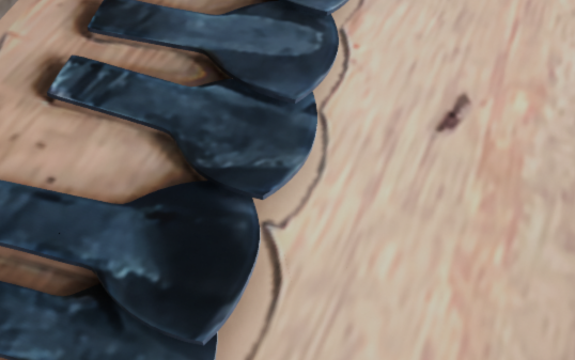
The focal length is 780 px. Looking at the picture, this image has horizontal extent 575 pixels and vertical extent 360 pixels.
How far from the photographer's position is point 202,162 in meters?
0.225

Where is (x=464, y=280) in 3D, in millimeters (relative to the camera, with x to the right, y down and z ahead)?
(48, 27, 210)

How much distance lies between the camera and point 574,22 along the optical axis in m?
0.281

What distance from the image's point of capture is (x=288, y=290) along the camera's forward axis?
20.6cm

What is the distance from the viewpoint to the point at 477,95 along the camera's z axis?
255 mm

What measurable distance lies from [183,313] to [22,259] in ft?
0.159

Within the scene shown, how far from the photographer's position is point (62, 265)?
0.680 ft

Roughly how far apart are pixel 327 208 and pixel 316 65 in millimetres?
54

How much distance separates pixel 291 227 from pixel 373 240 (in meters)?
0.023

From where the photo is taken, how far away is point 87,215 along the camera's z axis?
21.4 cm

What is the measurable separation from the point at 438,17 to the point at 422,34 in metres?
0.012

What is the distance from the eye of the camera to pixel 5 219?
0.691ft

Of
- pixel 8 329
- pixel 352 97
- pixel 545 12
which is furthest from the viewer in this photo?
pixel 545 12

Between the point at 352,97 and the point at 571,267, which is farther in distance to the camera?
the point at 352,97

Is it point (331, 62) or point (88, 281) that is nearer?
point (88, 281)

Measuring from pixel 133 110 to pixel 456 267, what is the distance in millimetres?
106

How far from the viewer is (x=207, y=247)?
0.204 meters

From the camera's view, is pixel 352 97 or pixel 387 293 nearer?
pixel 387 293

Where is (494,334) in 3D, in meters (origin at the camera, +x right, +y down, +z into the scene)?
(0.053, 0.040, 0.200)

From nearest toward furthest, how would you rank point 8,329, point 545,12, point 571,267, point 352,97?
point 8,329 → point 571,267 → point 352,97 → point 545,12

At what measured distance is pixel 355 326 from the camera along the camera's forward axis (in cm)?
20.0

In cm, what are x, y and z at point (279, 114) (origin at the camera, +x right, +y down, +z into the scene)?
(-0.2, -2.0, 24.0)
